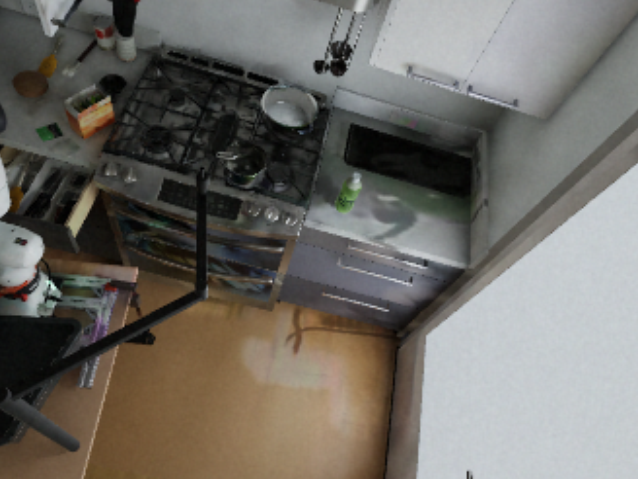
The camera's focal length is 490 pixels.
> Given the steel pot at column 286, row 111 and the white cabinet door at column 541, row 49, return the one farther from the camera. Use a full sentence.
Of the steel pot at column 286, row 111 and the white cabinet door at column 541, row 49, the more remote from the camera is the steel pot.
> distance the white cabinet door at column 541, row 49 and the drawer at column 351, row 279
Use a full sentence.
The segment joining the white cabinet door at column 541, row 49 and the drawer at column 351, row 279 has a length of 1.19 m.
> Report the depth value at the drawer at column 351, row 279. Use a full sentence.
From the lens, the drawer at column 351, row 279 is about 2.21 m away.
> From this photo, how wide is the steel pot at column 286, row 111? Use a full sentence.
The true width of the steel pot at column 286, row 111 is 0.22 m.
